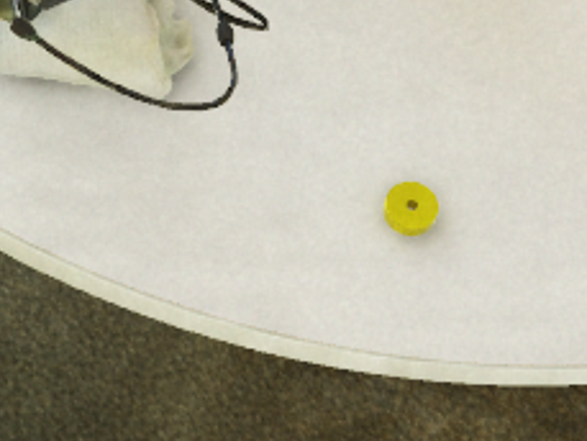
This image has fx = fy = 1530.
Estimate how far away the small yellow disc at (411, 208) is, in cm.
101.1
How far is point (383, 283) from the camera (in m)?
1.003
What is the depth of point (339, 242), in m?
1.011
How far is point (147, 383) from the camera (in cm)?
170.6
